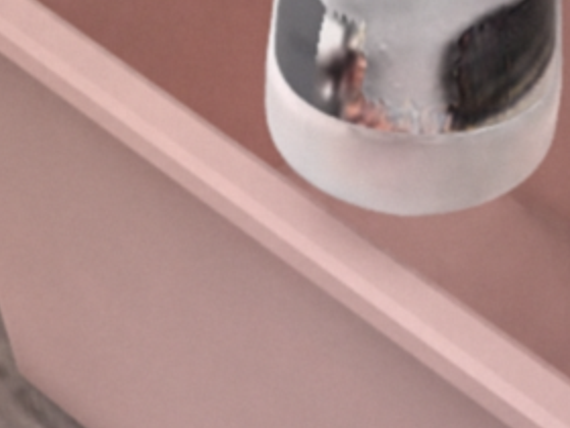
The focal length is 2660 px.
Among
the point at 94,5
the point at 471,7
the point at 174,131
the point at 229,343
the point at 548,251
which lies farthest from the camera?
the point at 548,251

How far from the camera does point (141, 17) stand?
2.527 feet

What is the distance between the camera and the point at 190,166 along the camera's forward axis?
1.930ft

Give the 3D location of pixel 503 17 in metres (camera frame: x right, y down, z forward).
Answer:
(0.042, -0.038, 0.516)

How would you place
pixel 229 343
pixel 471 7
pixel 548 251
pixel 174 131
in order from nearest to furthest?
pixel 471 7, pixel 174 131, pixel 229 343, pixel 548 251

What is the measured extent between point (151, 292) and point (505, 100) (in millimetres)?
174

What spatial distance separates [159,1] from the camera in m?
0.773

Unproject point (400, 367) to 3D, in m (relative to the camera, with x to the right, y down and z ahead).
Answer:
(0.026, 0.034, 0.597)

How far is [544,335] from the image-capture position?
800mm

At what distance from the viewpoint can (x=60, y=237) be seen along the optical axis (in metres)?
0.705

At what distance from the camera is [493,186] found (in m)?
0.543

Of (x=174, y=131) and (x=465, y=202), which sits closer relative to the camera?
(x=465, y=202)

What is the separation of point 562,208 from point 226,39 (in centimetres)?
11.8

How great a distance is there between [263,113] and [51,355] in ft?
0.380

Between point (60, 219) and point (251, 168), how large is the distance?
124 millimetres

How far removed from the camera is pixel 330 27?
1.704 ft

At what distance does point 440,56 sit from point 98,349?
24.1cm

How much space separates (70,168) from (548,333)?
0.191 m

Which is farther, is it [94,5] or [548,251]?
[548,251]

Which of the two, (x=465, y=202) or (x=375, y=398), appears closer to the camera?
(x=465, y=202)

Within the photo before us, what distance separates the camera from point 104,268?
69.4cm

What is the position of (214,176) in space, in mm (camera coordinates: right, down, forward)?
(-15, -8, 585)

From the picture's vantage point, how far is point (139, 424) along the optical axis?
743 millimetres
